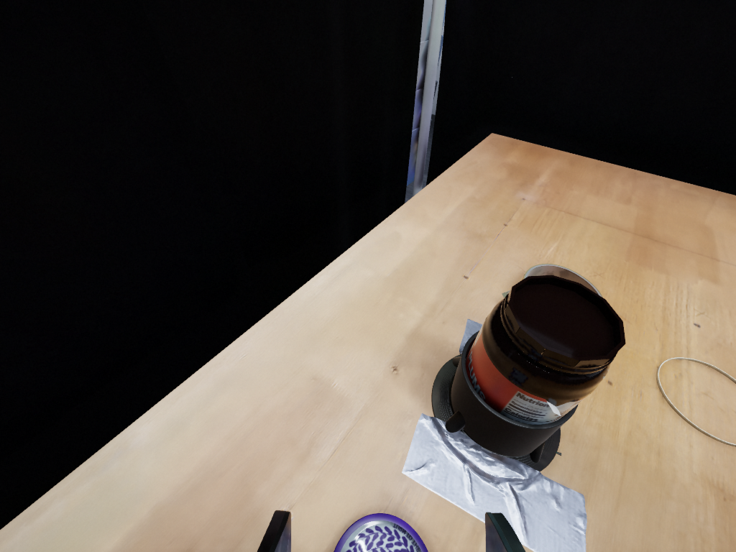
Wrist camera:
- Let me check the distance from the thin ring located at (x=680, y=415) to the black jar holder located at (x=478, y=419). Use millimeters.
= 195
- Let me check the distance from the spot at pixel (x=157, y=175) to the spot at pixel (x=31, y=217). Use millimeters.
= 132
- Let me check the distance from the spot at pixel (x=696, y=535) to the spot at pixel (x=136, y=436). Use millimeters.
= 416
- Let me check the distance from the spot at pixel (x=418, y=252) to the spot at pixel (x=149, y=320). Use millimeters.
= 439
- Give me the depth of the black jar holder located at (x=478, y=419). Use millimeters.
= 215
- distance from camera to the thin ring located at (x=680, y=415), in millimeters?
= 260
